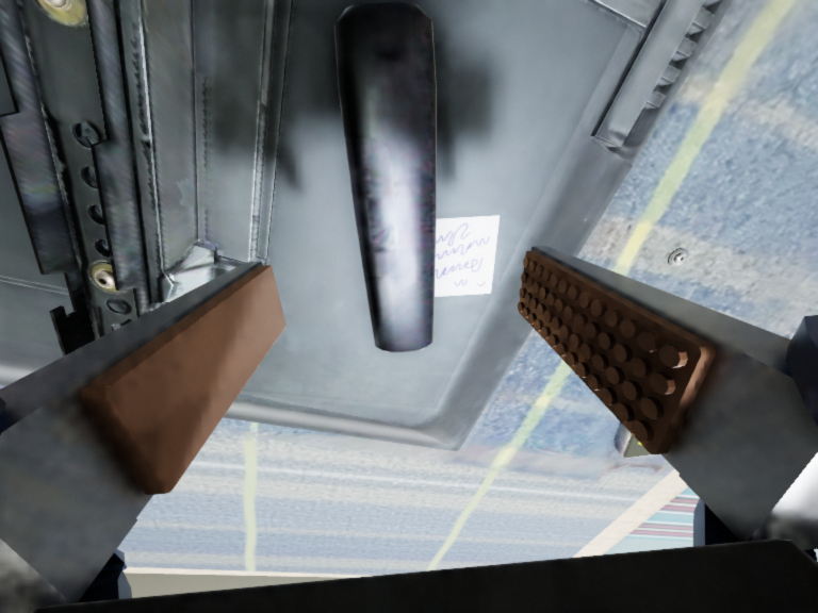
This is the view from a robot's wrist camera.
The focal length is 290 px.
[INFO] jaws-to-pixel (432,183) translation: Right 1.9 centimeters; up 2.8 centimeters; forward 6.7 centimeters.
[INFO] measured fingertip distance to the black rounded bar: 6.8 centimeters.
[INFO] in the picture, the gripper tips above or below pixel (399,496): Above.
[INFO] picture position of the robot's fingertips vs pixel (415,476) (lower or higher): Higher.
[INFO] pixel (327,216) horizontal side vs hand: Left.
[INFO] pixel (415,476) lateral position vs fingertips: Right 2.1 centimeters.
